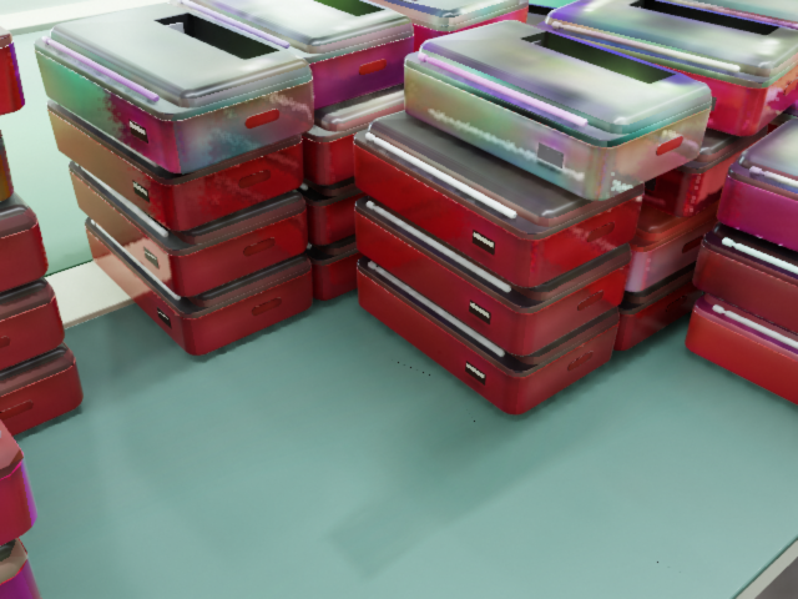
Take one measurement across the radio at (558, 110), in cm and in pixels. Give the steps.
Actual size ≈ 12.6 cm
Opposite edges: (405, 59), (696, 157)
Size in pixels = √((696 − 405)² + (157 − 59)²) = 307 px
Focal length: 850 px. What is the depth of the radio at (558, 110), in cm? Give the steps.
Distance from the camera = focal length × actual size / size in pixels = 850 × 12.6 / 307 = 34.9 cm
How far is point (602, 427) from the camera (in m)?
0.364
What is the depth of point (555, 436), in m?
0.358
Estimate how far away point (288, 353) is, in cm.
39.9
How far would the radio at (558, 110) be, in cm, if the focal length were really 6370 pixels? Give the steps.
Distance from the camera = focal length × actual size / size in pixels = 6370 × 12.6 / 307 = 261.4 cm
